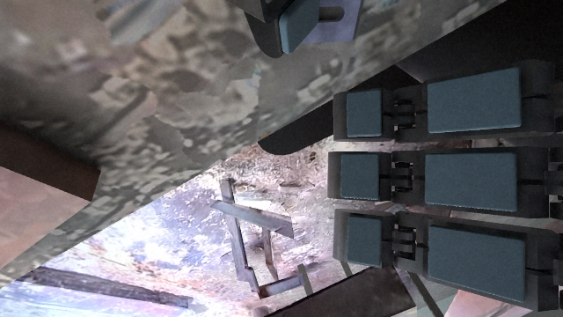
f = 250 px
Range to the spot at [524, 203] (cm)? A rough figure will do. 9
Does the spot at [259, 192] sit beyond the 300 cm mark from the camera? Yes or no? no
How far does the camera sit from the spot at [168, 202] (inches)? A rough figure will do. 49
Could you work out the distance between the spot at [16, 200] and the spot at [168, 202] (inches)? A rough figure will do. 48
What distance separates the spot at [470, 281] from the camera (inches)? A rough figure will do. 4
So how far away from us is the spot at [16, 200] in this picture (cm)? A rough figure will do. 12
